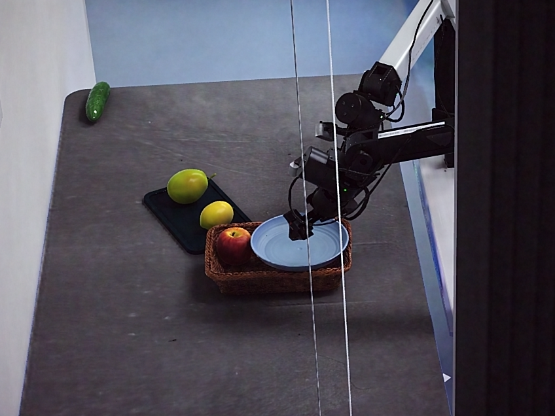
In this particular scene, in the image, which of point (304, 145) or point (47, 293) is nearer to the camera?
point (47, 293)

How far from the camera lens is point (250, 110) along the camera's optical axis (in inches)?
164.96

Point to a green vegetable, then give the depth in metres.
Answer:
(103, 89), 4.234 metres

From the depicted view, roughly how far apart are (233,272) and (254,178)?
1.276ft

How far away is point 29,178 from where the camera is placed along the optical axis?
3619 millimetres

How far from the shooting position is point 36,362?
133.70 inches

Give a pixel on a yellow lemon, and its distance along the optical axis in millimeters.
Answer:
(222, 210), 3717 millimeters

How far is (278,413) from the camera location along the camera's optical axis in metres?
3.232

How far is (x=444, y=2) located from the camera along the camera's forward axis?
11.995 ft

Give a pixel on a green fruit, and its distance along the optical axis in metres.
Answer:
[184,185], 3.797 metres

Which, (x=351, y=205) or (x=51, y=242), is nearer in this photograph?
(x=351, y=205)

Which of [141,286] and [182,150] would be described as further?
[182,150]

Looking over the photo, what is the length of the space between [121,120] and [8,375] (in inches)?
43.98

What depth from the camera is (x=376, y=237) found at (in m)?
3.705

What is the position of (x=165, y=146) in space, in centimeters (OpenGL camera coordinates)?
(-25.6, 14.0, -406.4)

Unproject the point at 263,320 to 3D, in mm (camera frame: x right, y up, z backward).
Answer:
(-27, -220, -3475)

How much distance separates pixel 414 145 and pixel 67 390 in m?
0.790

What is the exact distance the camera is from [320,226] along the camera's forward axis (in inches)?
143.15

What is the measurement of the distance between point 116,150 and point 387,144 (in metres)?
1.025

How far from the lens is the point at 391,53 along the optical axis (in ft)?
11.856
